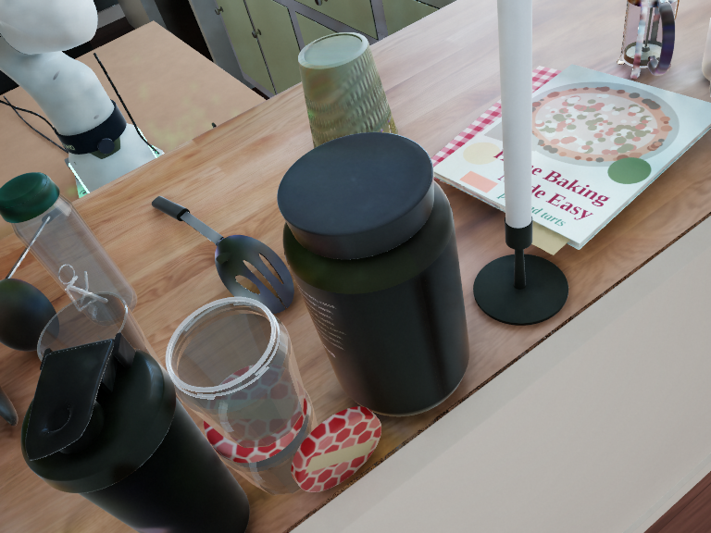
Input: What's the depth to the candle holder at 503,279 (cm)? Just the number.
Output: 61.8
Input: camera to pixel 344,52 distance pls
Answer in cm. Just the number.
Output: 75.0
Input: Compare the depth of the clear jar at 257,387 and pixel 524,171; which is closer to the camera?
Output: clear jar at 257,387
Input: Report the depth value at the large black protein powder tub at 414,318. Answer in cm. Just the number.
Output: 43.2
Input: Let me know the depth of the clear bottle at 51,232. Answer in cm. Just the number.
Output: 59.3
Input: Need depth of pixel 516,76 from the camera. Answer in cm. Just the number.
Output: 42.7
